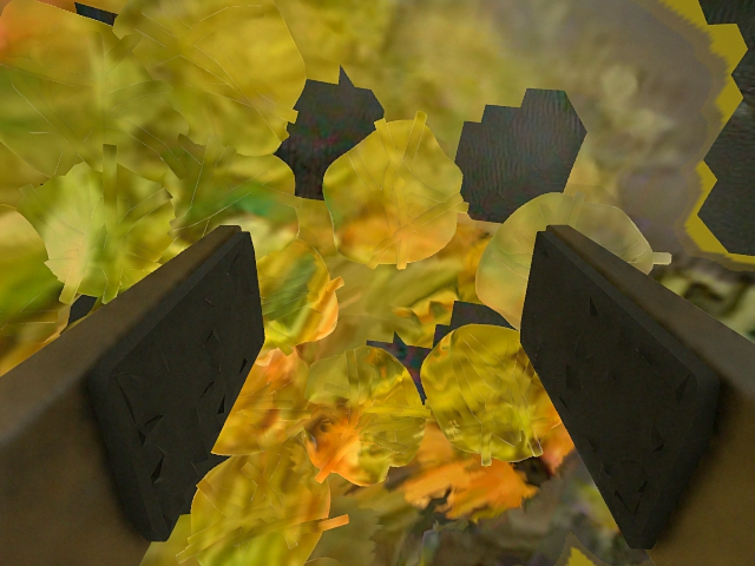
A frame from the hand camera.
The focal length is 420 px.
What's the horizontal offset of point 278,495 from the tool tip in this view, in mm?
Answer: left by 40
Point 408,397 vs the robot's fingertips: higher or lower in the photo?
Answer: lower
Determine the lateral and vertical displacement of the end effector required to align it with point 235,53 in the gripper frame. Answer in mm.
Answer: left by 43, up by 44
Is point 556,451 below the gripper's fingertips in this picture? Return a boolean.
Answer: true
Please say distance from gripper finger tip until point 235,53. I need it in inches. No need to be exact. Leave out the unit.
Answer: 3
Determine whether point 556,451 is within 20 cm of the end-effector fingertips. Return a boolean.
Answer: true
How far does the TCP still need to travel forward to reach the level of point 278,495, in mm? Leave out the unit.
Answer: 31
